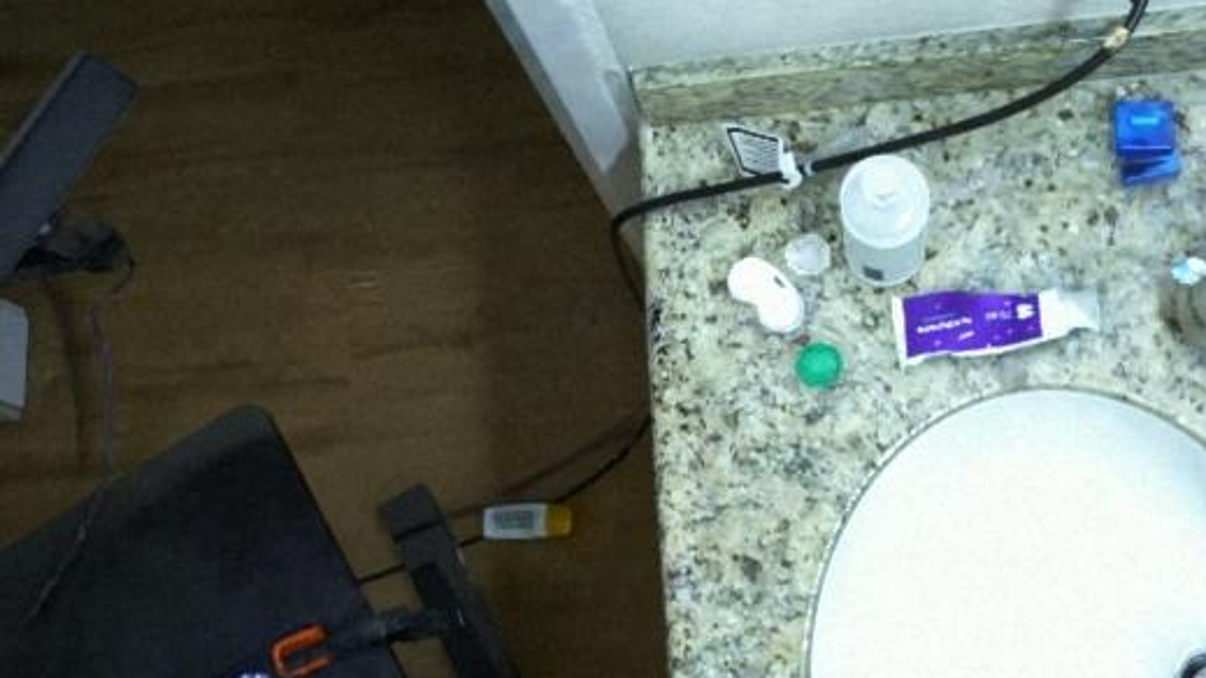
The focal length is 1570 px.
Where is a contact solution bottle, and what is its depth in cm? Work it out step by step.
Location: (895, 235)
Opposite edges: (841, 220), (927, 220)
Apparent size = 927 − 841 = 86 px
Physical size ≈ 5.5 cm
Distance from the camera = focal length × physical size ÷ apparent size = 1570 × 5.5 ÷ 86 = 100.4 cm
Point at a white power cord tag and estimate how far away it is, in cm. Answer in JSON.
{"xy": [770, 159], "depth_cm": 108.8}
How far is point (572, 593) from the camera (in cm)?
192.0
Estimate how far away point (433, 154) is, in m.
2.09
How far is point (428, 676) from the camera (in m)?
1.91
